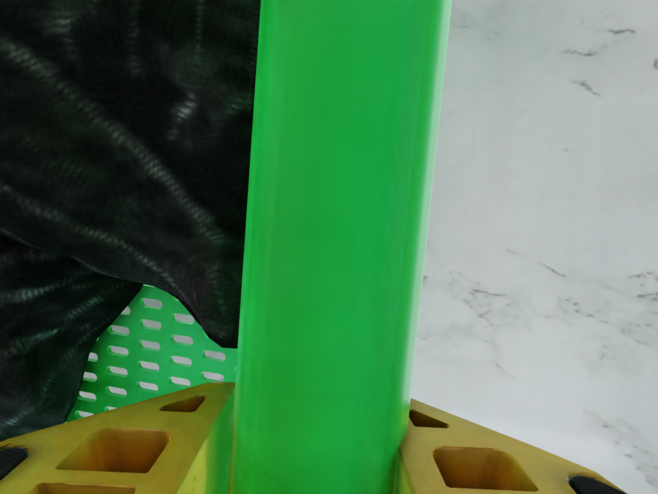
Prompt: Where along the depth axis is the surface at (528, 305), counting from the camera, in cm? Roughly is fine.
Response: 22 centimeters

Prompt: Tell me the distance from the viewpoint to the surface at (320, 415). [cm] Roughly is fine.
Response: 7 centimeters

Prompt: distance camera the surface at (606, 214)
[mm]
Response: 204 millimeters

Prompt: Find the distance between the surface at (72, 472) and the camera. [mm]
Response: 61 millimeters

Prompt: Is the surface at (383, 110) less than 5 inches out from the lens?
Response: Yes

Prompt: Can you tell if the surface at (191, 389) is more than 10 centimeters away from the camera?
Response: No

